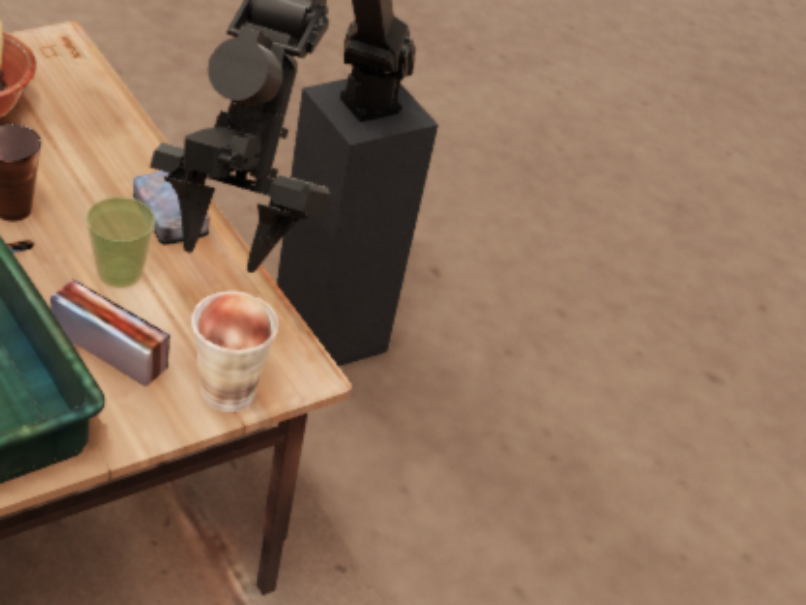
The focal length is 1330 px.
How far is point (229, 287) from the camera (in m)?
1.57
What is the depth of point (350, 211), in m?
1.88
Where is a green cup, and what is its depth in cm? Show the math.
Location: (124, 259)
Edge pixels: (119, 197), (119, 288)
Size in the image = 288 - 197 = 91 px
Physical size ≈ 10.4 cm
Depth = focal length * physical size / size in the image = 1330 * 10.4 / 91 = 152.0 cm
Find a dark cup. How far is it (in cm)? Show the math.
Location: (4, 145)
Edge pixels: (8, 123), (8, 222)
Size in the image = 222 - 123 = 99 px
Physical size ≈ 11.6 cm
Depth = focal length * physical size / size in the image = 1330 * 11.6 / 99 = 155.8 cm
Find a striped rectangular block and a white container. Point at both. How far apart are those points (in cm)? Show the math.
Striped rectangular block: pixel (91, 310), depth ≈ 145.0 cm
White container: pixel (229, 368), depth ≈ 137.2 cm
Difference across the image ≈ 16.5 cm
Depth difference = 145.0 - 137.2 = 7.8 cm
Total distance = sqrt(difference across the image^2 + depth difference^2) = sqrt(16.5^2 + 7.8^2) = 18.3 cm
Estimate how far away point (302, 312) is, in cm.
207.9
